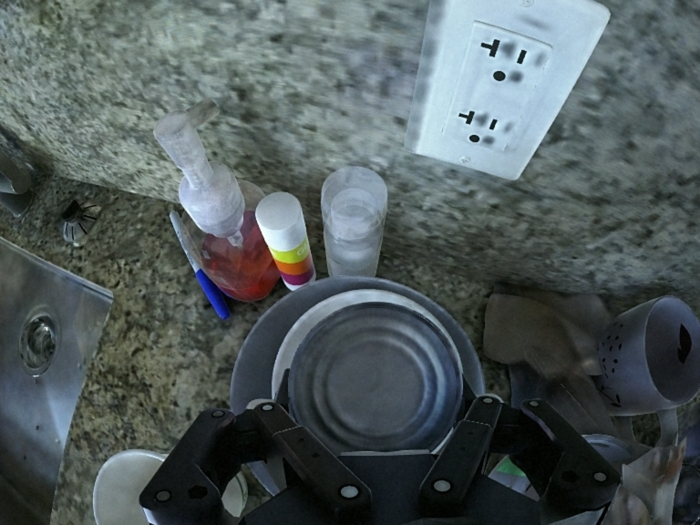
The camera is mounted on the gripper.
Measured from the camera, is the clear container at (x=353, y=236) farther than the small striped cylinder at (x=298, y=272)? True or false?
Answer: False.
What's the 3D distance the clear container at (x=353, y=236) to the small striped cylinder at (x=298, y=272)? A rough figure will do. Say it as you would aloud.
Answer: Seven centimetres.
How far away from the viewer does the point at (x=460, y=481) sit? A rough figure will do. Say it as you would aloud.
Answer: Eight centimetres.
Could you work out the distance between the point at (x=460, y=481) and the point at (x=419, y=14)? A rough figure will do. Say it as you would aloud.
Answer: Sixteen centimetres.
How far off is the point at (x=406, y=330) from the point at (x=211, y=148)? A rough figure will do. Say it as you would aloud.
Answer: Twenty centimetres.
